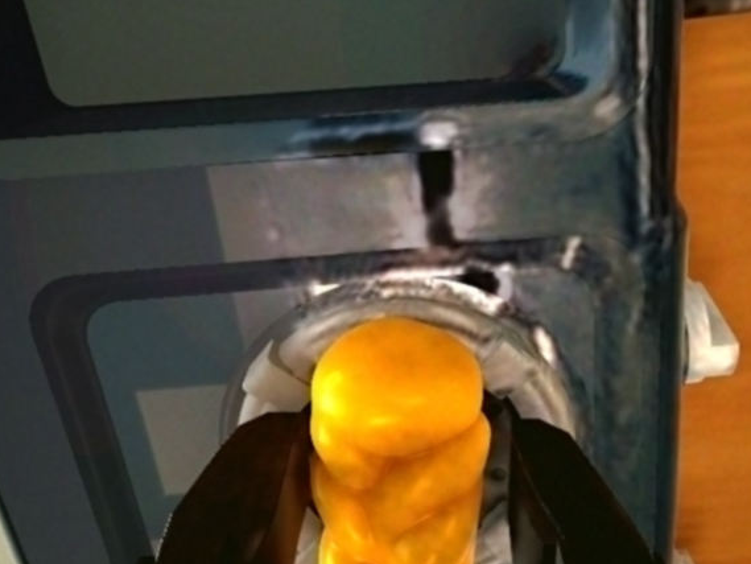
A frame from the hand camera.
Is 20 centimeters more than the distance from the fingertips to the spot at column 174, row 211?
yes
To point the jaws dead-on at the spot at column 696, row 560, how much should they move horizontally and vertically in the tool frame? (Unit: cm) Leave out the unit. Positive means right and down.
10.0, 8.1
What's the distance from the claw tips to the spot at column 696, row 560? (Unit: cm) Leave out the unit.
13.9
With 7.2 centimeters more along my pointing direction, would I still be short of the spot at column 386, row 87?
no
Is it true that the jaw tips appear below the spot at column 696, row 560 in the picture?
no
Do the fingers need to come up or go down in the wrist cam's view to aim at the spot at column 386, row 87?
up
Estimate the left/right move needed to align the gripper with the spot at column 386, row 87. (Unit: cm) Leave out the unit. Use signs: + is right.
-0.5
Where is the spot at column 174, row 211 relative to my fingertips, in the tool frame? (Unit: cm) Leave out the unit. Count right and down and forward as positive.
-4.9, -5.8, 0.9
